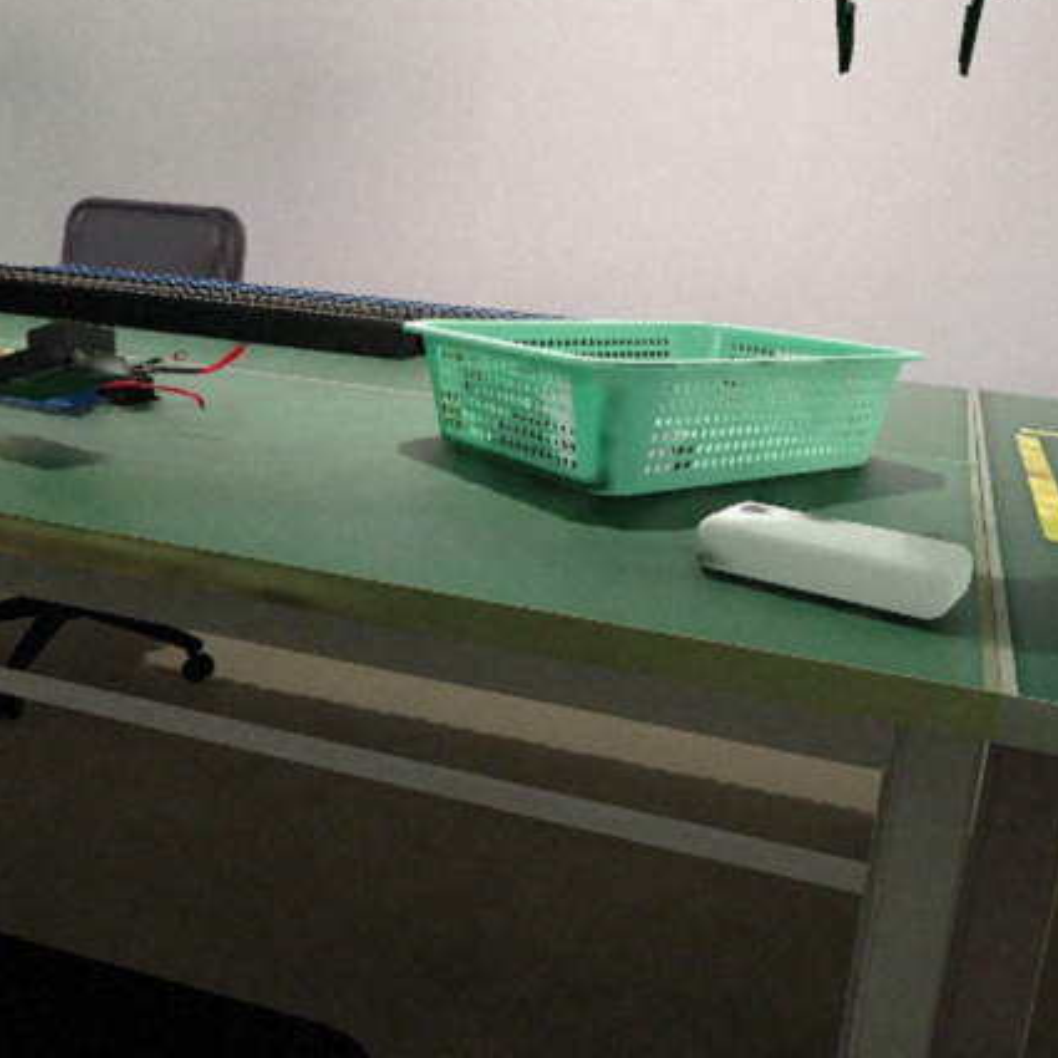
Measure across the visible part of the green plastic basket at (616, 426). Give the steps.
True span ≈ 39.5 cm
Edge pixels: (436, 408), (885, 408)
Apparent span = 885 − 436 = 449 px
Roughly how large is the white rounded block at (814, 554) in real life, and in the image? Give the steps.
True span ≈ 15.6 cm
Edge pixels: (697, 530), (967, 587)
Apparent span = √((967 − 697)² + (587 − 530)²) = 276 px
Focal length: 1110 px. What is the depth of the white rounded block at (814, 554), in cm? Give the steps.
Distance from the camera = focal length × true span ÷ apparent span = 1110 × 15.6 ÷ 276 = 62.7 cm
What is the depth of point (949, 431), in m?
1.25
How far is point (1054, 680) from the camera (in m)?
0.54
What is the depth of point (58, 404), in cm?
96.2
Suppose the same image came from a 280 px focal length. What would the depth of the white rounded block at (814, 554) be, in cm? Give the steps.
Distance from the camera = focal length × true span ÷ apparent span = 280 × 15.6 ÷ 276 = 15.8 cm
